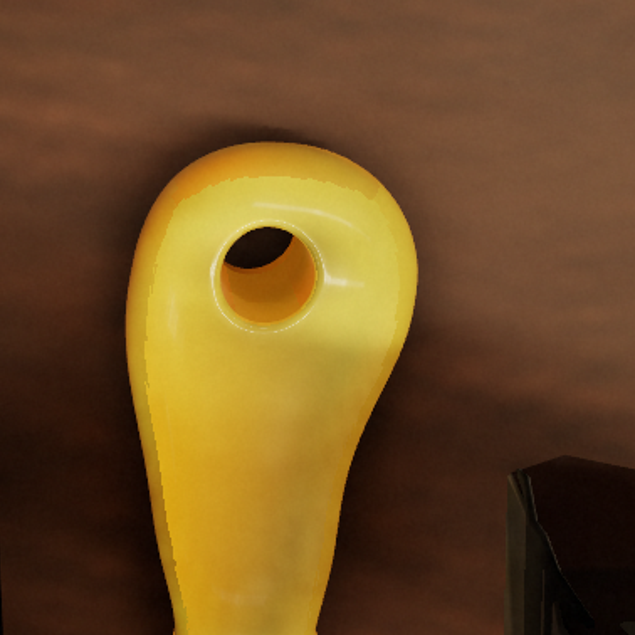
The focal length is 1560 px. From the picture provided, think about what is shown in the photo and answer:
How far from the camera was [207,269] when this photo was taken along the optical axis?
0.13 metres

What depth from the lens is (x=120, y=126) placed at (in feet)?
0.49

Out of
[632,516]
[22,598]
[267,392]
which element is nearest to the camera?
[632,516]

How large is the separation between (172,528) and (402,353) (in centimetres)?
3.0

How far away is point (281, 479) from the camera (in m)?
0.14

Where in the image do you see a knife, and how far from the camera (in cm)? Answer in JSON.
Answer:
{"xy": [237, 414], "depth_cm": 13.8}

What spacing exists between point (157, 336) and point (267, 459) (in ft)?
0.05

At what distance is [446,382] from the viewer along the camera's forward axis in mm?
156

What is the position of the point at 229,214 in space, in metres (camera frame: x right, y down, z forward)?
(-0.008, -0.009, 0.134)

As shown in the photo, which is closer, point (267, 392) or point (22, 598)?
point (267, 392)

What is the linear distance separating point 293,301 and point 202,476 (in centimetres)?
1.8

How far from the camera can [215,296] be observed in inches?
5.27

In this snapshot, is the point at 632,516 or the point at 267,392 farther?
the point at 267,392

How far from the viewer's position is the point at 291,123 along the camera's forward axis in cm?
15.1

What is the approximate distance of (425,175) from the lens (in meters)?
0.15

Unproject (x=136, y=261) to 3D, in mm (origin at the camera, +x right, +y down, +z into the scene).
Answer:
(-16, -5, 139)

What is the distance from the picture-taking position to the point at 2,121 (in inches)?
5.94
